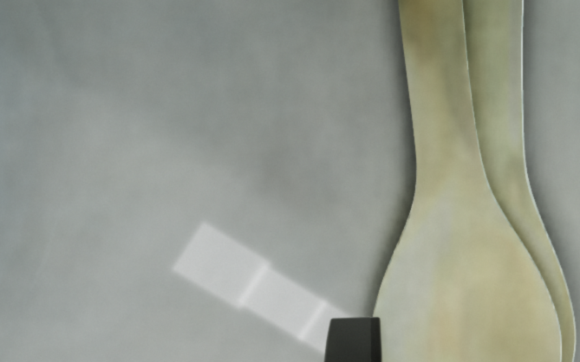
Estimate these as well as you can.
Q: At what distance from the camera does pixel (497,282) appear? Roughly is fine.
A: Pixel (497,282) has a depth from the camera of 8 inches.
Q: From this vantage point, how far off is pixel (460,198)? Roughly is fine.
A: The depth of pixel (460,198) is 8 inches.
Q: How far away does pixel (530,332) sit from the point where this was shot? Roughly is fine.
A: The depth of pixel (530,332) is 8 inches.
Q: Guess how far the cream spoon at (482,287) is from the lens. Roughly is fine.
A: In camera coordinates, the cream spoon at (482,287) has a depth of 9 inches.
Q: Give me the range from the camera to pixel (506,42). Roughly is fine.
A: Looking through the camera, pixel (506,42) is about 8 inches away.
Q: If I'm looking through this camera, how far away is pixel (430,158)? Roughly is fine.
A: Pixel (430,158) lies at roughly 8 inches from the camera.
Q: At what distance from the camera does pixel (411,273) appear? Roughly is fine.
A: Looking through the camera, pixel (411,273) is about 8 inches away.
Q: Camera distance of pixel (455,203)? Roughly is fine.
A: By my estimate, pixel (455,203) is 8 inches from the camera.
